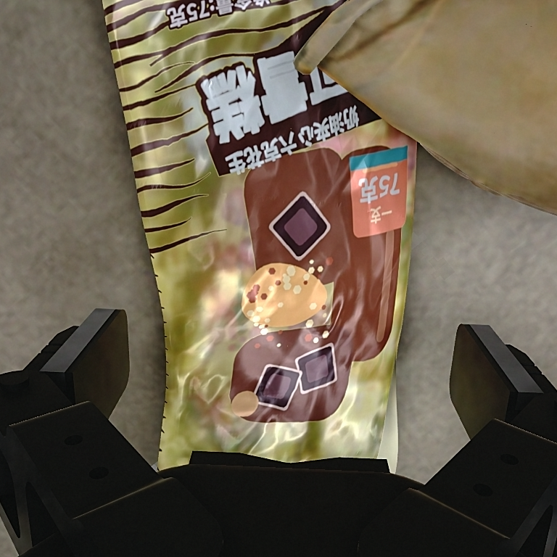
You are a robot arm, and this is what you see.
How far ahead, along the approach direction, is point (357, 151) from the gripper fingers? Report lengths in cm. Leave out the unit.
1.7
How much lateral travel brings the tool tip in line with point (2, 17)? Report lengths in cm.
7.7 left
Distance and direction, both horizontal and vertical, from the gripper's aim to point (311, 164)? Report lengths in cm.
0.5 right, 4.6 up
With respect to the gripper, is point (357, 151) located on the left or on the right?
right
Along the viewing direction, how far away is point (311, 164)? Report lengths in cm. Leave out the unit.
15.4
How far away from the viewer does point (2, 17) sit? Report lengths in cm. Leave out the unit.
15.3
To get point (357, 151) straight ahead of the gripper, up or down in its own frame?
up
